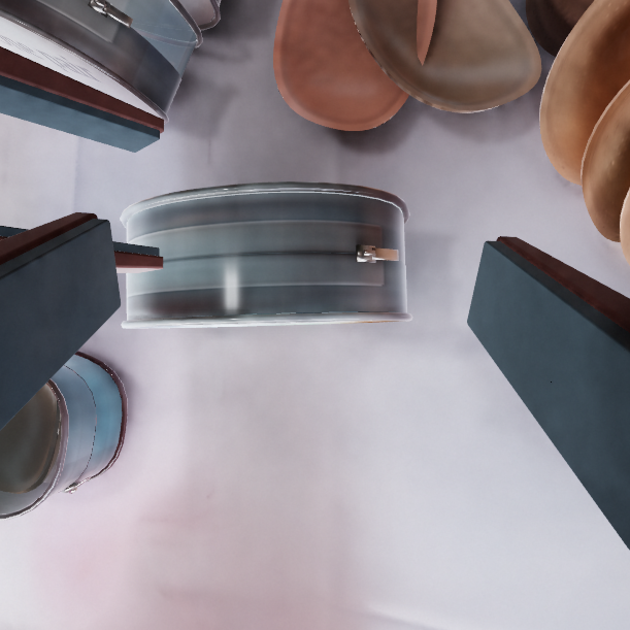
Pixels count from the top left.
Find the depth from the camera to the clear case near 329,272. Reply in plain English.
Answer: Relative to the camera, the clear case near 329,272 sits at a depth of 202mm.
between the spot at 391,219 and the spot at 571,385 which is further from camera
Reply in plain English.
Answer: Checking the spot at 391,219 against the spot at 571,385, the farther from the camera turns out to be the spot at 391,219.
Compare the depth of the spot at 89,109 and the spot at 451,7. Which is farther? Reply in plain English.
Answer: Of the spot at 89,109 and the spot at 451,7, the one sitting further away is the spot at 451,7.
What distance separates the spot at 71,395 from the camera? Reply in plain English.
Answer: Looking through the camera, the spot at 71,395 is about 296mm away.
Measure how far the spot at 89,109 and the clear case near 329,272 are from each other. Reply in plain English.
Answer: Measured in 3D, the distance from the spot at 89,109 to the clear case near 329,272 is 108mm.
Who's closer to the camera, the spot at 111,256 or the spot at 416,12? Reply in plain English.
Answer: Of the spot at 416,12 and the spot at 111,256, the one nearer the lens is the spot at 111,256.
